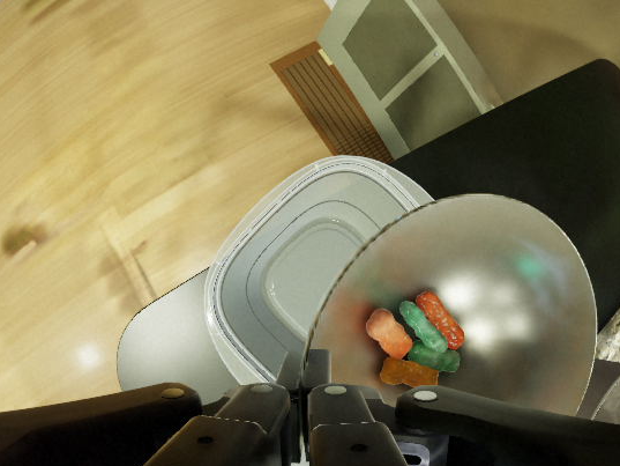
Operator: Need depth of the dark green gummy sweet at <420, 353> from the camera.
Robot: Roughly 15.3 cm
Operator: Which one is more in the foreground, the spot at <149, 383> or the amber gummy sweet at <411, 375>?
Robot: The amber gummy sweet at <411, 375>
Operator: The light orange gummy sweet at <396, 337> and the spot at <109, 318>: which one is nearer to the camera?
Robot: The light orange gummy sweet at <396, 337>
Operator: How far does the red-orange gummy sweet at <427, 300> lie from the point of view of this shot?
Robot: Roughly 15.3 cm
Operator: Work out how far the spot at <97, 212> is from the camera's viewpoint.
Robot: Roughly 97.2 cm
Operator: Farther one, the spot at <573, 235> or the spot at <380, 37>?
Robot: The spot at <380, 37>
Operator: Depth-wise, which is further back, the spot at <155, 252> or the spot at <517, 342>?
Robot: The spot at <155, 252>
